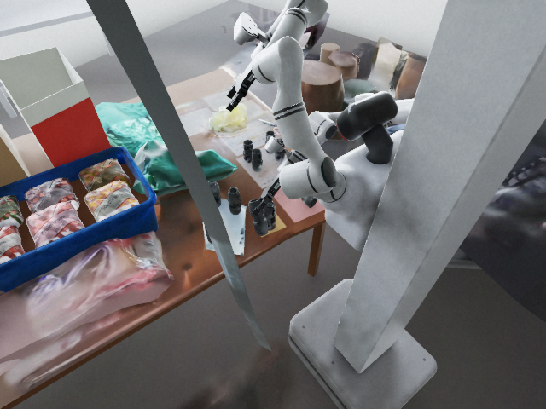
Need depth of the point at [262, 225] from the camera. Reply in plain English. Answer: Looks like 1128 millimeters.
What distance separates the snack pack @ [55, 227] from the camera? Reply in plain English. Answer: The depth is 1075 millimeters.
Distance of the crumpled yellow sheet @ [218, 123] from camera < 1000 millimeters? (yes/no) Answer: no
